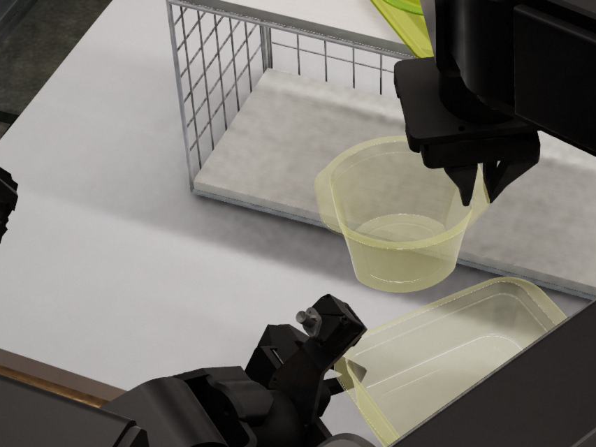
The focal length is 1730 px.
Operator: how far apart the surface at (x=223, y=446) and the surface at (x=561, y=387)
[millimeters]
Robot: 423 mm
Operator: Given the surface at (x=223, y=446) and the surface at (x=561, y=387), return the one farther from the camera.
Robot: the surface at (x=223, y=446)
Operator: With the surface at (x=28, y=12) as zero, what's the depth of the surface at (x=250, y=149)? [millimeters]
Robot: -1188 mm
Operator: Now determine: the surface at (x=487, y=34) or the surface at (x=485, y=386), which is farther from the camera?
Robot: the surface at (x=487, y=34)
